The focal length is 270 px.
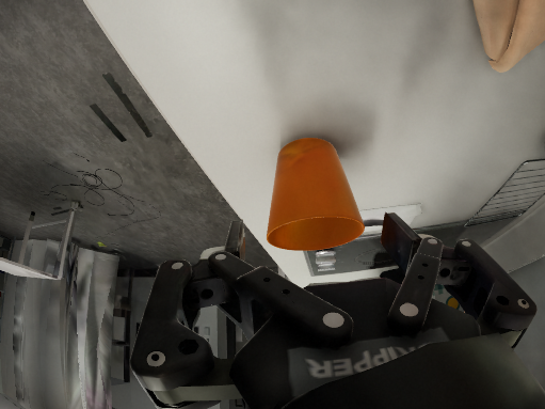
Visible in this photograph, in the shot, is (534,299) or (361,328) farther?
(534,299)

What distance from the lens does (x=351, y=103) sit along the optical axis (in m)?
0.192

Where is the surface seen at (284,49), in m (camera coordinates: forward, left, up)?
(0.150, -0.007, 0.095)

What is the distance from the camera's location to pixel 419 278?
86 millimetres

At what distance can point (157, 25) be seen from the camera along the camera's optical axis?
12.6 centimetres

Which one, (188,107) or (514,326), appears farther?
(188,107)

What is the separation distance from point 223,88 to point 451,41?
0.533 ft

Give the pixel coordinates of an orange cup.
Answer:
(308, 213)

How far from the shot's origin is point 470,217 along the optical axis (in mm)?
421

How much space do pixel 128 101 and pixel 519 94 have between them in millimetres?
1480

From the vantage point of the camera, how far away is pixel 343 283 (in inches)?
3.83

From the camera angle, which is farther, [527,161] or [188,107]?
[527,161]

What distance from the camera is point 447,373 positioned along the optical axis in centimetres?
3.1

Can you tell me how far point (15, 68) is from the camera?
821 millimetres

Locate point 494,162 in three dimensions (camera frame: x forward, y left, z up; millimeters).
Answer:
(259, -277, 52)

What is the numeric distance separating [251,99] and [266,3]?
0.076m

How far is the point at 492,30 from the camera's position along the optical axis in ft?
0.348

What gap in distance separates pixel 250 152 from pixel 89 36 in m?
1.161
